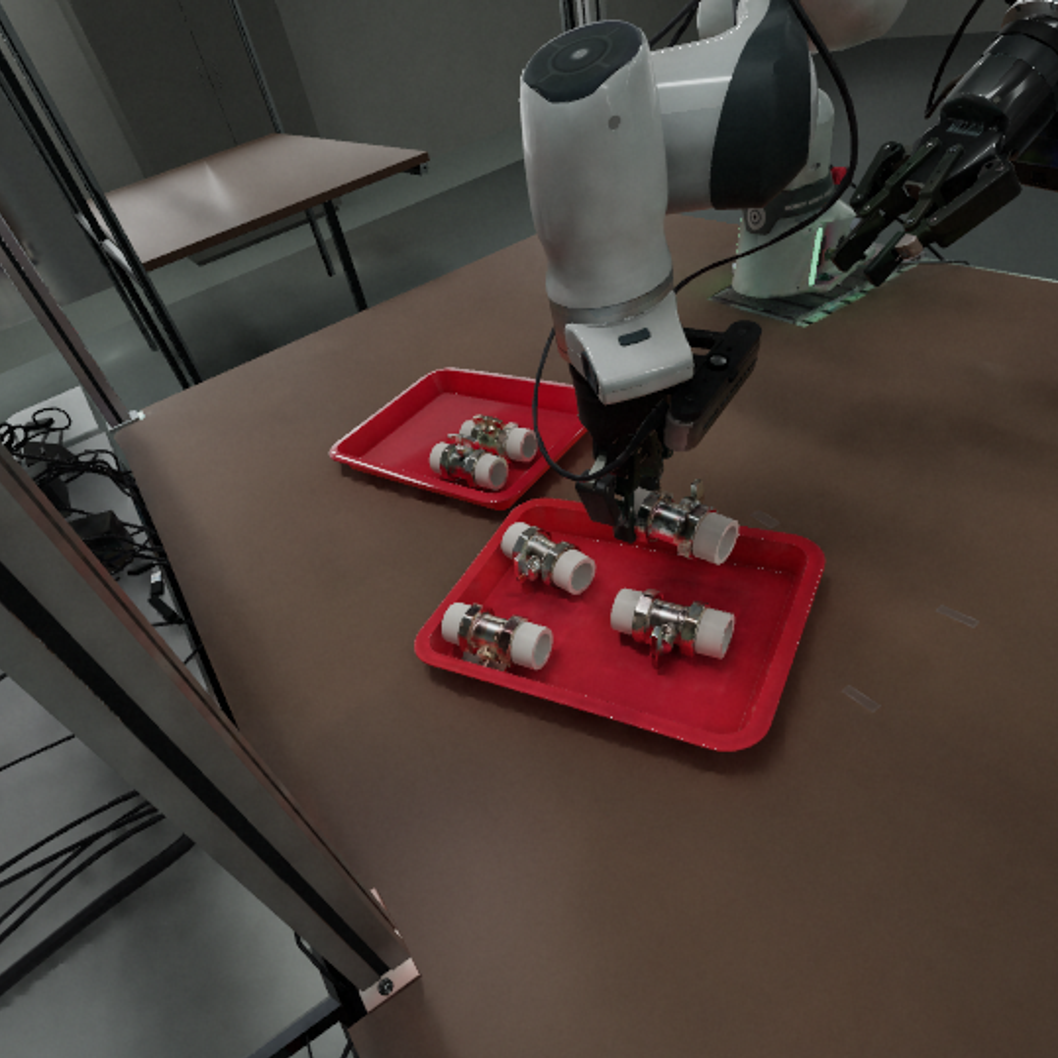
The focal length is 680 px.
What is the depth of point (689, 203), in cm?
47.9
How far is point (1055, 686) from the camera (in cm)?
53.0
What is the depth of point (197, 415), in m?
1.245
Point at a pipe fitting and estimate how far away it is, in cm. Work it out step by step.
Position in the image: (468, 466)
Endpoints: (434, 449), (508, 474)
Span in pixels = √((508 − 434)² + (474 − 449)²) = 78 px
True span ≈ 10.4 cm
Distance from the camera = focal length × true span ÷ span in pixels = 680 × 10.4 ÷ 78 = 90.7 cm
